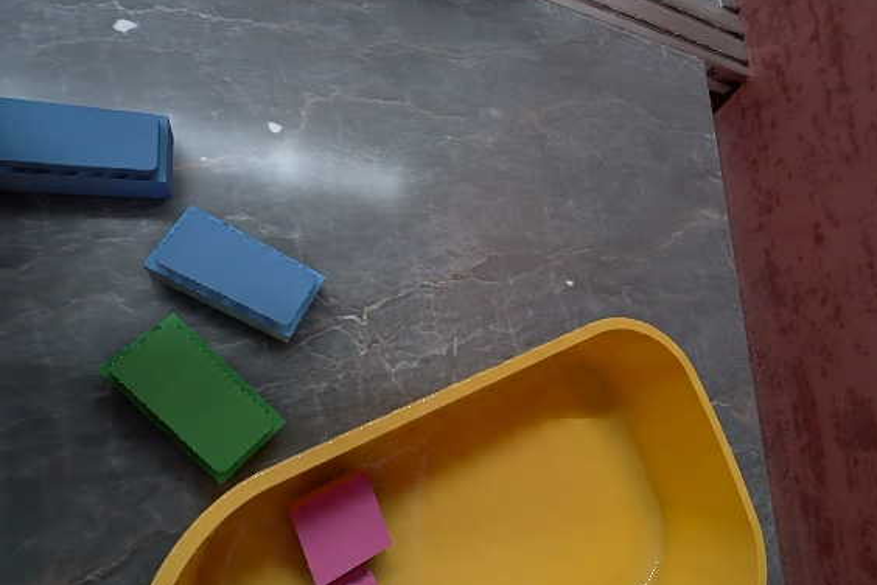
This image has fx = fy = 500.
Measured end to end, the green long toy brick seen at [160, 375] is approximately 0.062 metres.
